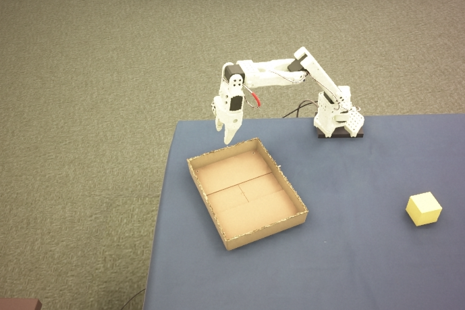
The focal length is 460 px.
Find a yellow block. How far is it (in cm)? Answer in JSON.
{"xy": [423, 202], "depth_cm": 84.2}
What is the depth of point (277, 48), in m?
2.638
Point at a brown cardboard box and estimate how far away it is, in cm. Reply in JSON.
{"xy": [265, 207], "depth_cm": 91.0}
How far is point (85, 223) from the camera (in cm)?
185.5
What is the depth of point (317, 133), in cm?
105.2
